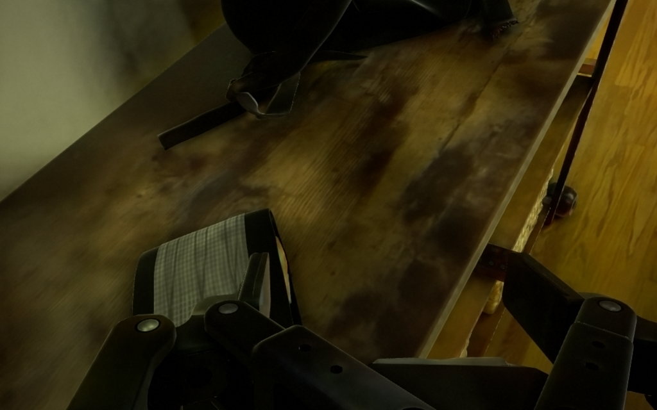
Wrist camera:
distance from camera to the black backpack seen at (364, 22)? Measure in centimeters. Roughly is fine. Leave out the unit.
36
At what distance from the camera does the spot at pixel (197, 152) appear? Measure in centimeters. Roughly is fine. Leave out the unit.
34
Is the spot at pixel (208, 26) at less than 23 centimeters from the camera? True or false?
False
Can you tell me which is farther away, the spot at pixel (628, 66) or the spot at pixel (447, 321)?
spot at pixel (628, 66)
